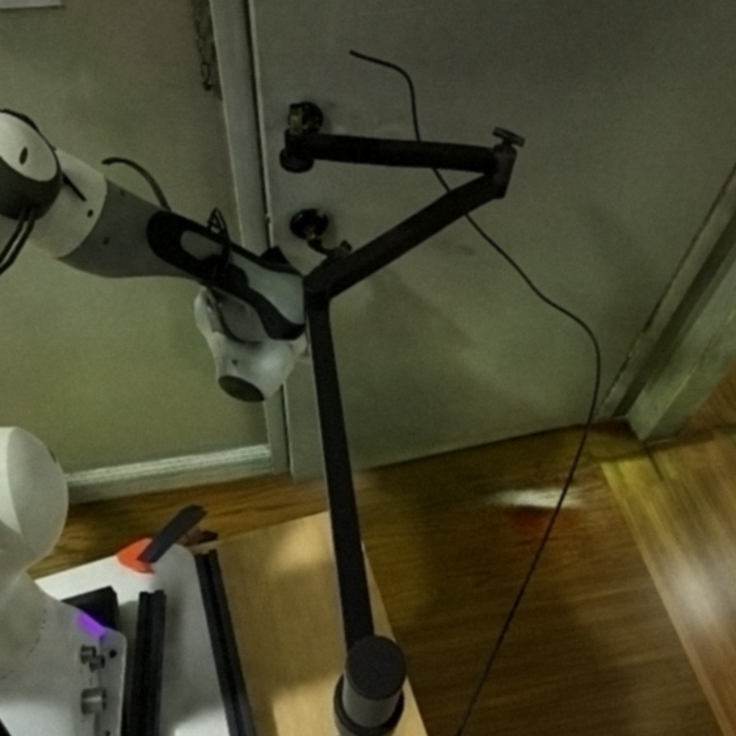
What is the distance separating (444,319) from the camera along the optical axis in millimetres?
1505

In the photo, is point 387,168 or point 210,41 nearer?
point 210,41

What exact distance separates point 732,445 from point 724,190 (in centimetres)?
94.4

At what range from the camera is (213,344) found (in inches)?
37.87

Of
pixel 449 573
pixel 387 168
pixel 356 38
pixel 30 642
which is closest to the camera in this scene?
pixel 30 642

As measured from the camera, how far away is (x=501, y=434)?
2.005 m

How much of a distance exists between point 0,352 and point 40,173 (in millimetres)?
877

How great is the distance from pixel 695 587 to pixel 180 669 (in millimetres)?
1487

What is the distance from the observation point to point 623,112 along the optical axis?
118.9cm

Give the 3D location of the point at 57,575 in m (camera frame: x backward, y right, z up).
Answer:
(-0.833, -0.380, -0.254)

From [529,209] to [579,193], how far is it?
0.099 meters

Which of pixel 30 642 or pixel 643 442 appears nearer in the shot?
pixel 30 642

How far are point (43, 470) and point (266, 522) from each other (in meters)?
1.422

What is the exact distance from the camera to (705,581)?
179.6cm

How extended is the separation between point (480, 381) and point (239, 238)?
2.492 ft

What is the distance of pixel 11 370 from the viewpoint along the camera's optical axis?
4.601 ft

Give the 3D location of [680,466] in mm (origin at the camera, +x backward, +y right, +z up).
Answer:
(-2008, 907, -287)

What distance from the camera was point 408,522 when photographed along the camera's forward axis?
1.858 m

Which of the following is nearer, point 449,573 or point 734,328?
point 734,328

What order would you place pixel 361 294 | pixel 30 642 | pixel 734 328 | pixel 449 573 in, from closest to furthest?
1. pixel 30 642
2. pixel 361 294
3. pixel 734 328
4. pixel 449 573

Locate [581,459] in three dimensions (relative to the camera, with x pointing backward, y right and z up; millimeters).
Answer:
(-2006, 621, -267)

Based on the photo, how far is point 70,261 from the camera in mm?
775

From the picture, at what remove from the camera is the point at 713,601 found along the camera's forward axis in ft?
5.791
